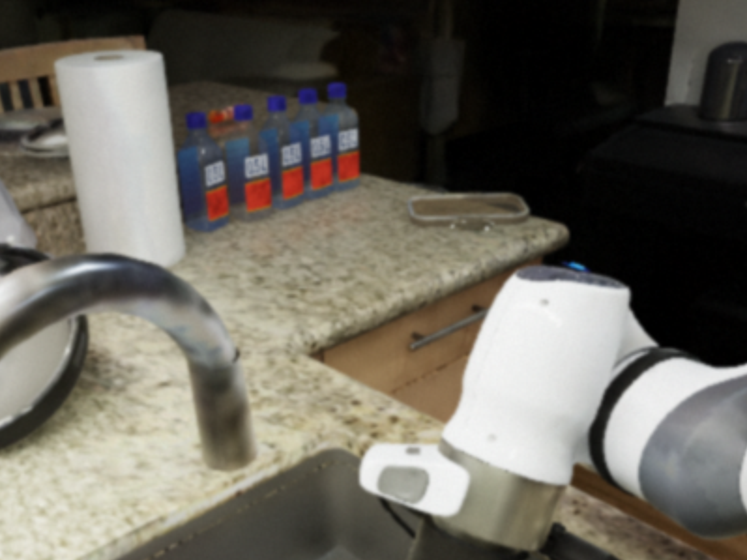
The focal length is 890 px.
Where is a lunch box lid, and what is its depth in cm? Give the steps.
Position in the image: (437, 216)
Opposite edges: (408, 211), (529, 211)
Size in the image = 529 - 408 = 121 px
Actual size ≈ 19.0 cm
Distance from the camera = focal length * actual size / size in the image = 890 * 19.0 / 121 = 139.8 cm
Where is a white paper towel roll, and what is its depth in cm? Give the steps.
Position in the image: (118, 216)
Opposite edges: (71, 166), (173, 154)
Size in the image = sqrt((173 - 71)^2 + (166 - 154)^2) = 103 px
Actual size ≈ 14.0 cm
Distance from the camera = focal length * actual size / size in the image = 890 * 14.0 / 103 = 121.0 cm
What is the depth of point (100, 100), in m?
1.15
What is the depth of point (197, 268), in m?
1.28
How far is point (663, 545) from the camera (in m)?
0.70
